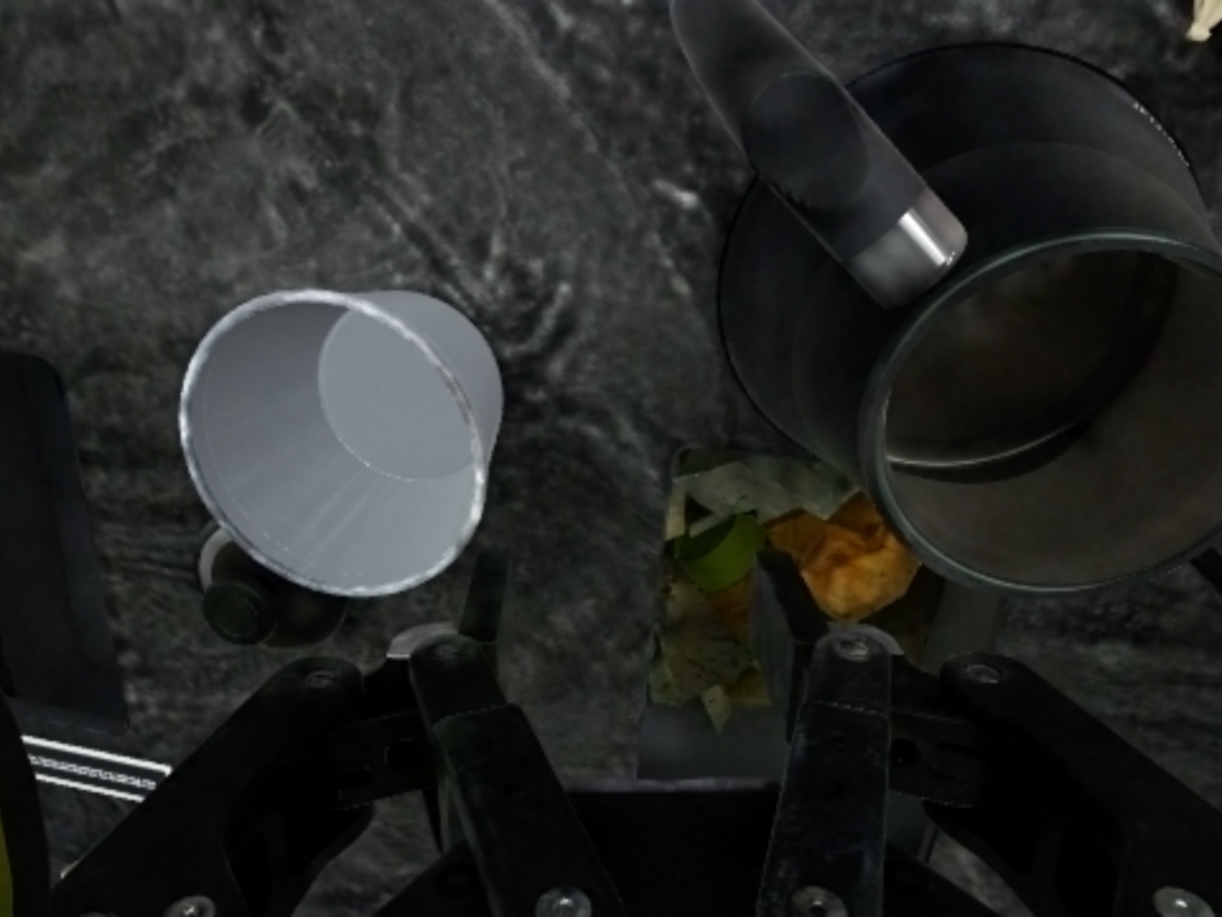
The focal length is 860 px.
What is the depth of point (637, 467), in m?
0.371
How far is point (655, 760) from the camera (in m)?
0.685
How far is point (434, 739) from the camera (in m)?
0.117
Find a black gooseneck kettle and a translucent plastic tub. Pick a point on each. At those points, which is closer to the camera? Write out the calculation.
Black gooseneck kettle: at (1027, 350), depth ~ 29.4 cm
Translucent plastic tub: at (291, 439), depth ~ 36.8 cm
Comparison: 29.4 < 36.8
Closer to the camera: black gooseneck kettle
